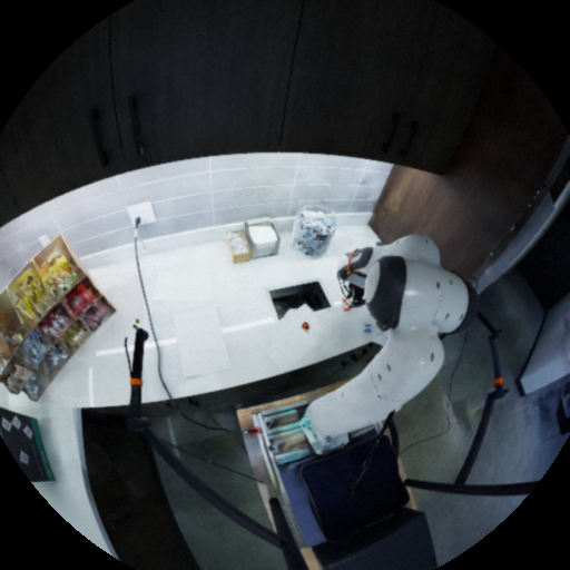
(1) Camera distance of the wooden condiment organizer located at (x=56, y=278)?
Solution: 0.508 m
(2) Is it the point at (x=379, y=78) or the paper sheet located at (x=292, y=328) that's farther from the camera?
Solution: the paper sheet located at (x=292, y=328)
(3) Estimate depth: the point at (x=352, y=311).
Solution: 0.997 m
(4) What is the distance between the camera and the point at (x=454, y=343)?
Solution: 1.948 m
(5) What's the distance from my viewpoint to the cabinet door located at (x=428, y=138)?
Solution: 0.600 m
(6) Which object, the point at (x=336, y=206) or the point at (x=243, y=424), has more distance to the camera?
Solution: the point at (x=336, y=206)
